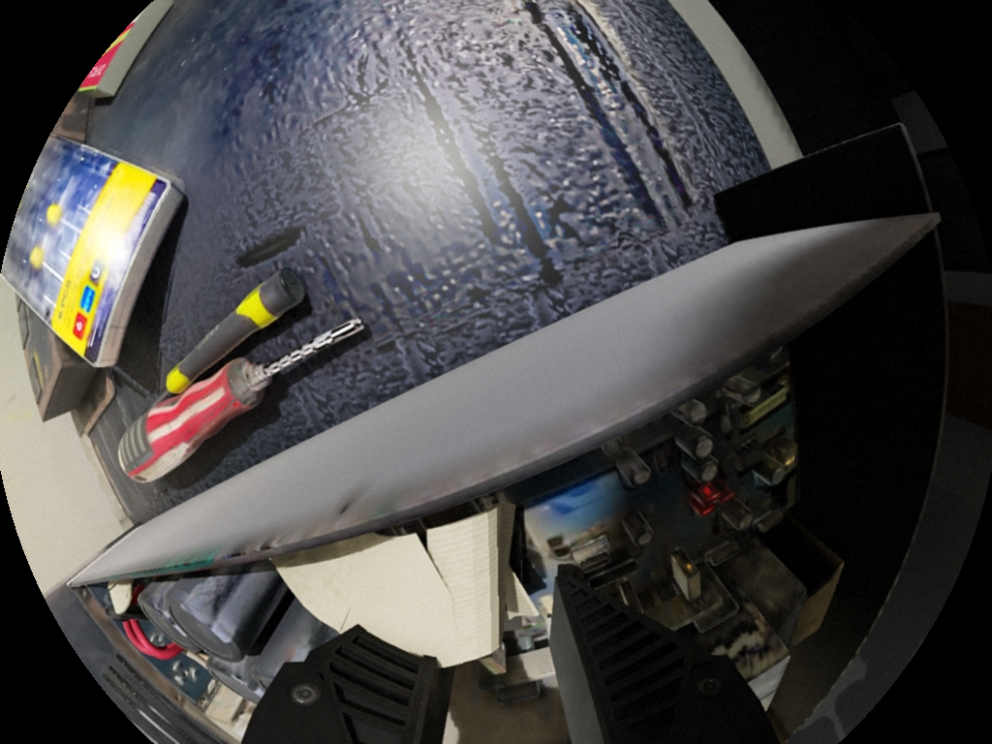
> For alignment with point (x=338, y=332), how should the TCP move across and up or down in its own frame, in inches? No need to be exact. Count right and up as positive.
[-2, 3]
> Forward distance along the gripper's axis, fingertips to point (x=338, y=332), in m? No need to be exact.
0.03
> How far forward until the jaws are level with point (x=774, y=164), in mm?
23
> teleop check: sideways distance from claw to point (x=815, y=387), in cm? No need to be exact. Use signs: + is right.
12
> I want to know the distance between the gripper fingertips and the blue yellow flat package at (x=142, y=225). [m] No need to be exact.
0.21
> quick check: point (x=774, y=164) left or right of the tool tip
right
